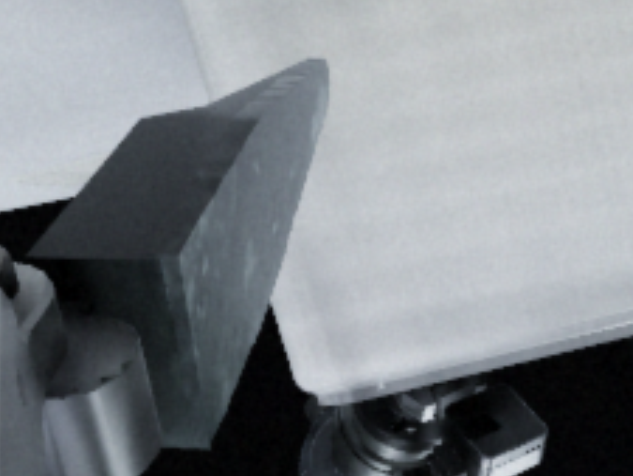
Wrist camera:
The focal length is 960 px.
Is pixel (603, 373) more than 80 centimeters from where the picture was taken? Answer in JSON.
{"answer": true}

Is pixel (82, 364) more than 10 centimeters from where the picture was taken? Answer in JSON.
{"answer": false}

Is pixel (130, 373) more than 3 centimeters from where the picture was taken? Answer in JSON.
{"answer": true}

